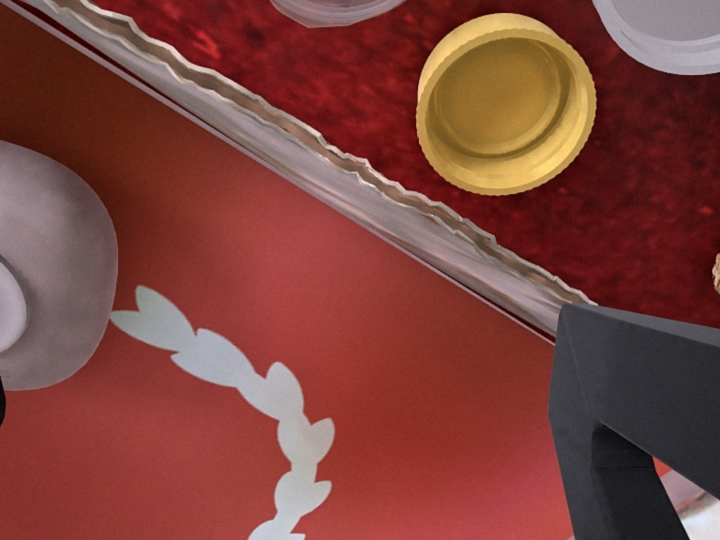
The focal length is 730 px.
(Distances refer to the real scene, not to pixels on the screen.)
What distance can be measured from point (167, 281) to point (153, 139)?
0.115 feet

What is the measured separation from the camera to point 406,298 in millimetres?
166

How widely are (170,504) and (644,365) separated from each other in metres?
0.182

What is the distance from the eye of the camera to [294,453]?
19.7cm

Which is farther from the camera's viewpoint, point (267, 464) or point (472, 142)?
point (267, 464)

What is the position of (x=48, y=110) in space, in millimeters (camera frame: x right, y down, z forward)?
(-60, -31, 139)

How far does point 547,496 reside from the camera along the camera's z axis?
208 mm

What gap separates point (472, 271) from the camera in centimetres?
13.8

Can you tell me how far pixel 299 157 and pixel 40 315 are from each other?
0.059 meters

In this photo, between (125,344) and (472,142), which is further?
(125,344)

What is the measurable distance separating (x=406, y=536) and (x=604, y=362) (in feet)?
0.562

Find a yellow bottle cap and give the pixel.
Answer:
(540, 102)

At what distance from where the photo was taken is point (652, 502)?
0.066 metres

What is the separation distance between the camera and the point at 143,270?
0.161 metres

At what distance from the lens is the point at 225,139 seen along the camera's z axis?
145mm

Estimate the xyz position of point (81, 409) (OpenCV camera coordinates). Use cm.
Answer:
(-7.2, 3.6, 18.7)

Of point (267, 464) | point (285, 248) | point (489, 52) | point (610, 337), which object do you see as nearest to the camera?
point (610, 337)

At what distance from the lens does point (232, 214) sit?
0.153m
